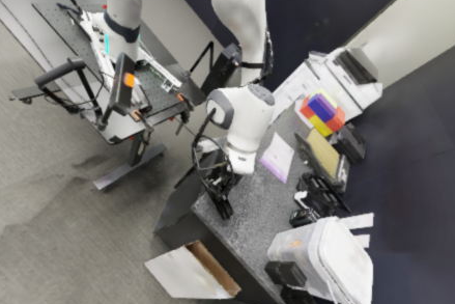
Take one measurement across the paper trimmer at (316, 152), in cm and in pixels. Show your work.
True size ~ 45.0 cm
Edges: (294, 132), (347, 181)
Size in pixels = sqrt((347 - 294)**2 + (181 - 132)**2) = 72 px
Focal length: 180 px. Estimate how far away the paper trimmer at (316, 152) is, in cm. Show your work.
Depth = focal length * true size / size in pixels = 180 * 45.0 / 72 = 112.5 cm
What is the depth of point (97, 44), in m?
0.733
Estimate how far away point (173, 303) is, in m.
1.239
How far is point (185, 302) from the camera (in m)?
1.275
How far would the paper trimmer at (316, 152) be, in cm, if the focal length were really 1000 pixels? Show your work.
Depth = focal length * true size / size in pixels = 1000 * 45.0 / 72 = 625.0 cm
